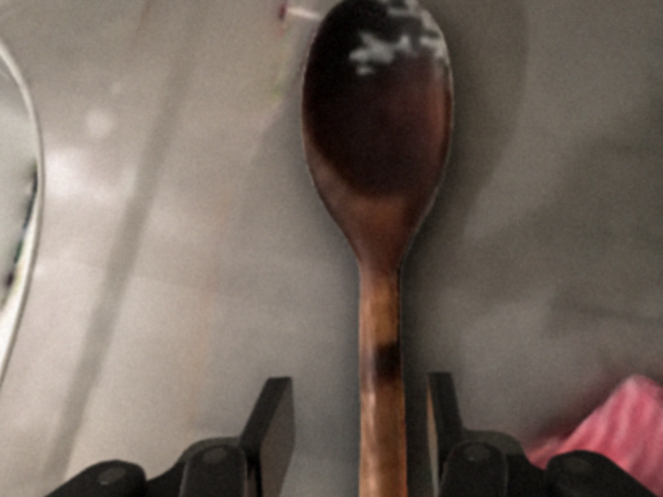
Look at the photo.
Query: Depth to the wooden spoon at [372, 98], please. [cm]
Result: 19.5 centimetres.
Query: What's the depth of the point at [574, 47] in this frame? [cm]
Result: 19.5 centimetres.
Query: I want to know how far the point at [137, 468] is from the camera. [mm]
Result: 118 millimetres.
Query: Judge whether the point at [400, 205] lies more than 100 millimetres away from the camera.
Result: Yes.
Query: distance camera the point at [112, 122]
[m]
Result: 0.215 metres.
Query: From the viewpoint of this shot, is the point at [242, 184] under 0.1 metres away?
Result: No.
